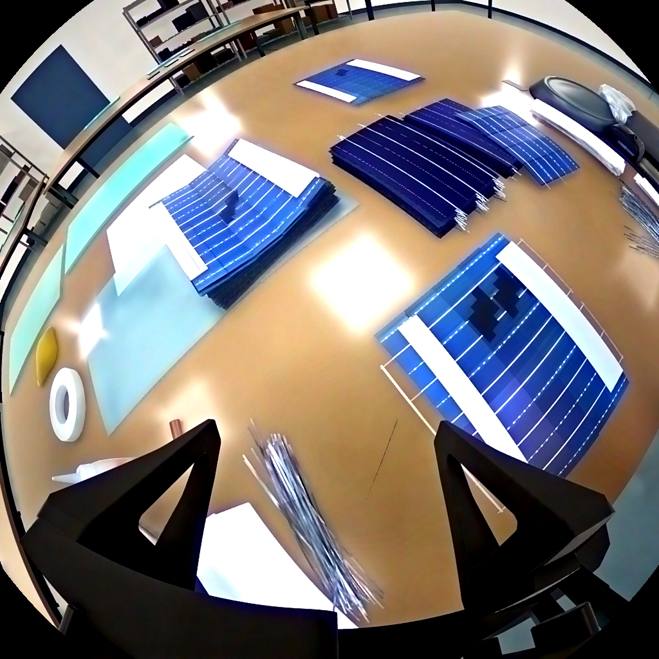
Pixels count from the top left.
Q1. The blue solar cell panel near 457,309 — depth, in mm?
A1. I'd say 225 mm.

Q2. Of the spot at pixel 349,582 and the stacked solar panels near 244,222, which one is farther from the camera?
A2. The stacked solar panels near 244,222, I'd say.

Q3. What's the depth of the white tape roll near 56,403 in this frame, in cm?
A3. The white tape roll near 56,403 sits about 30.3 cm away.

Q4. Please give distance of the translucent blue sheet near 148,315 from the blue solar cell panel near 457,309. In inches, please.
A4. approx 14.0 in

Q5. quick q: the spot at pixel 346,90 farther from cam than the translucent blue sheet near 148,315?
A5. Yes.

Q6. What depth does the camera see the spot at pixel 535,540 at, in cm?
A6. 4.1 cm.

